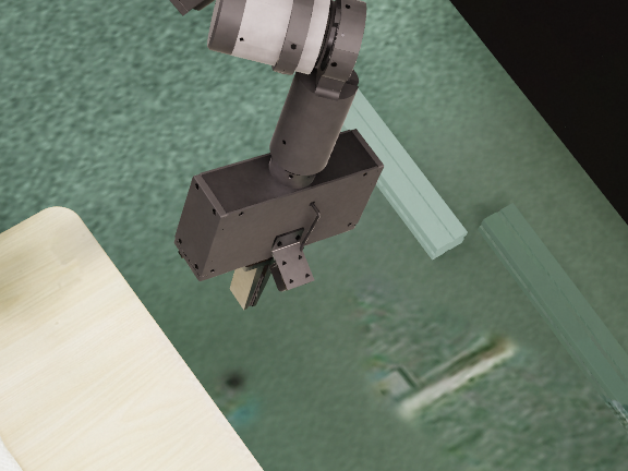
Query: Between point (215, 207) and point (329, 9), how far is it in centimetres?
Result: It's about 17.3 cm.
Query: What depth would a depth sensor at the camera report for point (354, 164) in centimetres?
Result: It's 103.4 cm away.
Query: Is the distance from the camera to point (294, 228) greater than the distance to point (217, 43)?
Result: yep
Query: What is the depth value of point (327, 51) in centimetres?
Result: It's 89.2 cm away.
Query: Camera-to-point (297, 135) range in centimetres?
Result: Approximately 95.2 cm.
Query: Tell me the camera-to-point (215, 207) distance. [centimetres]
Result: Maybe 96.6 cm.
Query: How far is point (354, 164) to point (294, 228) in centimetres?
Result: It's about 7.1 cm.
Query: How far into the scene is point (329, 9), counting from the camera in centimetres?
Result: About 90.4 cm.
